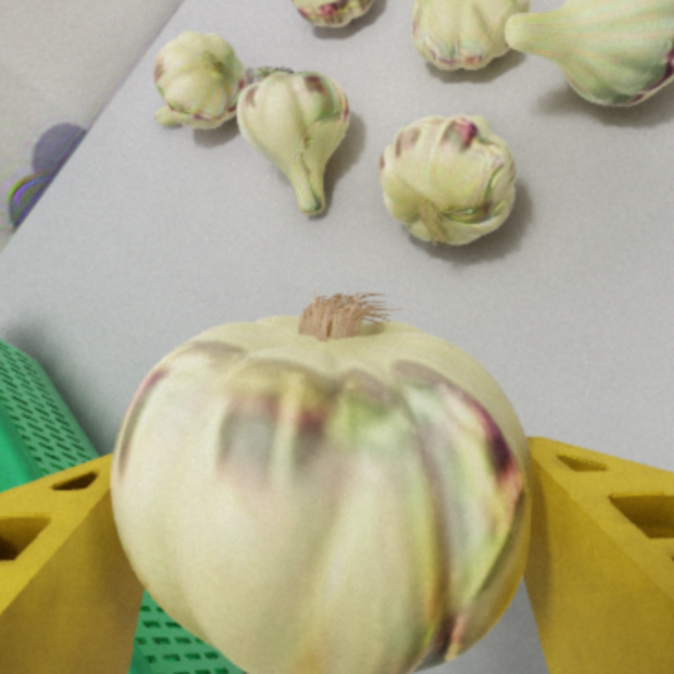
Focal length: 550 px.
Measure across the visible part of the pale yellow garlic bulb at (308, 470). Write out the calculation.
Real span ≈ 5.3 cm
Edges: (198, 335), (460, 655)
Span in pixels = √((460 − 198)² + (655 − 335)²) = 414 px
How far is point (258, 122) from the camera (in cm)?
29.9
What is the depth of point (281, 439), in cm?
6.2
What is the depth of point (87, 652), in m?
0.070
